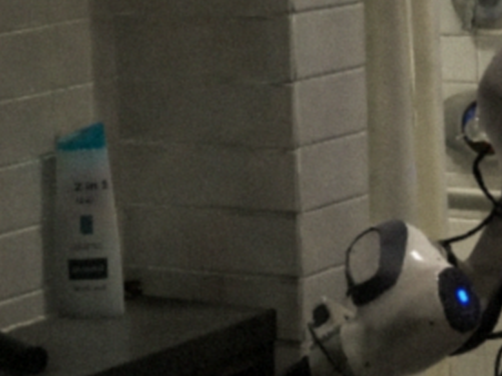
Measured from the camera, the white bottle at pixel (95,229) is 8 ft away.
